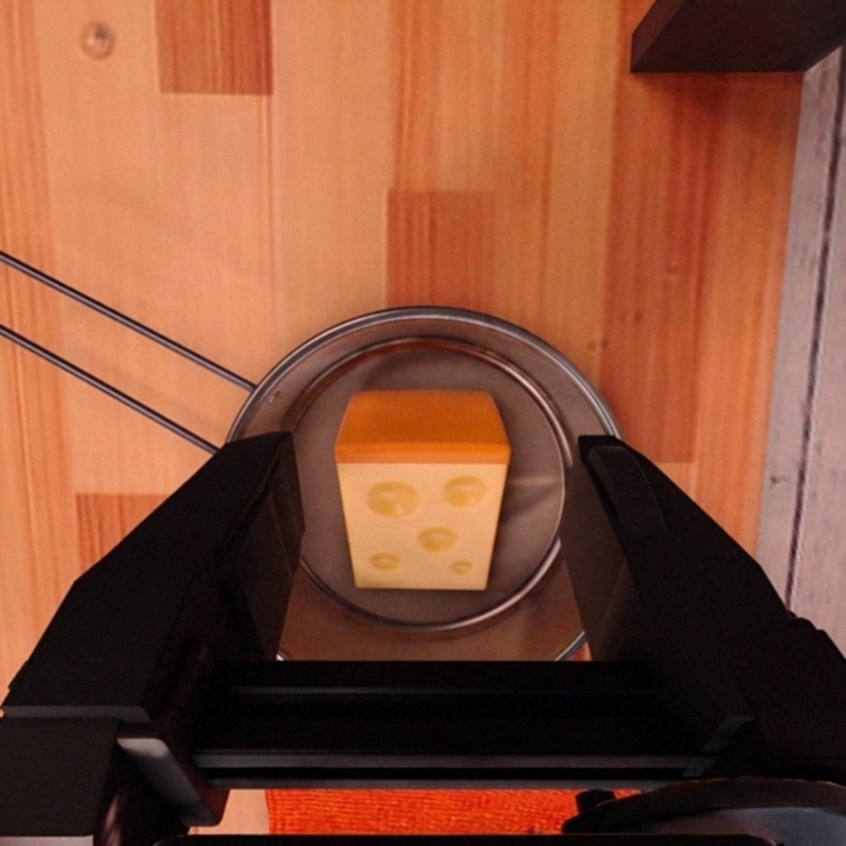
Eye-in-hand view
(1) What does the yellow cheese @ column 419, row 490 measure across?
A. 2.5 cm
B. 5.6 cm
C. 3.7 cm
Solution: C
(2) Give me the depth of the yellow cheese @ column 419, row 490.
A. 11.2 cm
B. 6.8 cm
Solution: A
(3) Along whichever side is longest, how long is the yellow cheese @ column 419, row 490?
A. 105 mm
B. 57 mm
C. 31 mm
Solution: B
